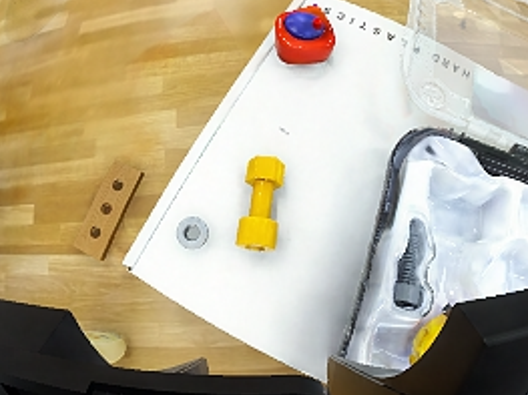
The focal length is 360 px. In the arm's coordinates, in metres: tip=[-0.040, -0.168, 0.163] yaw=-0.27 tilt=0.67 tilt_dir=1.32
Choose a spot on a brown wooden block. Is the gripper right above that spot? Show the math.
Brown wooden block: pixel (95, 213)
Spot straight below the gripper: (270, 336)
Offset right in the image ≈ -0.198 m
Offset up in the image ≈ 0.115 m
Image right, in the arm's axes = (cos(yaw), sin(yaw)) = (cos(-0.27), sin(-0.27)) = (0.964, -0.267)
Image up, in the arm's axes = (-sin(yaw), cos(yaw)) = (0.267, 0.964)
Move = offset right × image right + offset up × image up = -0.198 × (0.964, -0.267) + 0.115 × (0.267, 0.964) = (-0.160, 0.164) m
Goal = tip + move = (-0.040, -0.168) + (-0.160, 0.164) = (-0.200, -0.004) m
Length of the move = √((-0.160)² + 0.164²) = 0.229 m
Lined up (within 0.02 m)? 0.229 ≥ 0.02, so no
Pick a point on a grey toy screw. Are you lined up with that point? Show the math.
Grey toy screw: pixel (408, 289)
Spot straight below the gripper: (270, 336)
Offset right in the image ≈ 0.084 m
Offset up in the image ≈ 0.030 m
Image right, in the arm's axes = (cos(yaw), sin(yaw)) = (cos(-0.27), sin(-0.27)) = (0.964, -0.267)
Image up, in the arm's axes = (-sin(yaw), cos(yaw)) = (0.267, 0.964)
Move = offset right × image right + offset up × image up = 0.084 × (0.964, -0.267) + 0.030 × (0.267, 0.964) = (0.089, 0.006) m
Goal = tip + move = (-0.040, -0.168) + (0.089, 0.006) = (0.049, -0.162) m
Length of the move = √(0.089² + 0.006²) = 0.089 m
Lined up (within 0.02 m)? 0.089 ≥ 0.02, so no
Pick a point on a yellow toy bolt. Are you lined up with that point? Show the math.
Yellow toy bolt: pixel (272, 171)
Spot straight below the gripper: (270, 336)
Offset right in the image ≈ 0.005 m
Offset up in the image ≈ 0.119 m
Image right, in the arm's axes = (cos(yaw), sin(yaw)) = (cos(-0.27), sin(-0.27)) = (0.964, -0.267)
Image up, in the arm's axes = (-sin(yaw), cos(yaw)) = (0.267, 0.964)
Move = offset right × image right + offset up × image up = 0.005 × (0.964, -0.267) + 0.119 × (0.267, 0.964) = (0.037, 0.113) m
Goal = tip + move = (-0.040, -0.168) + (0.037, 0.113) = (-0.003, -0.055) m
Length of the move = √(0.037² + 0.113²) = 0.119 m
Lined up (within 0.02 m)? 0.119 ≥ 0.02, so no
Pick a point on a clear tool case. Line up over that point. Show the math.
Clear tool case: pixel (466, 29)
Spot straight below the gripper: (270, 336)
Offset right in the image ≈ 0.226 m
Offset up in the image ≈ 0.287 m
Image right, in the arm's axes = (cos(yaw), sin(yaw)) = (cos(-0.27), sin(-0.27)) = (0.964, -0.267)
Image up, in the arm's axes = (-sin(yaw), cos(yaw)) = (0.267, 0.964)
Move = offset right × image right + offset up × image up = 0.226 × (0.964, -0.267) + 0.287 × (0.267, 0.964) = (0.294, 0.216) m
Goal = tip + move = (-0.040, -0.168) + (0.294, 0.216) = (0.254, 0.048) m
Length of the move = √(0.294² + 0.216²) = 0.365 m
Lined up to begin with (within 0.02 m)? 0.365 ≥ 0.02, so no
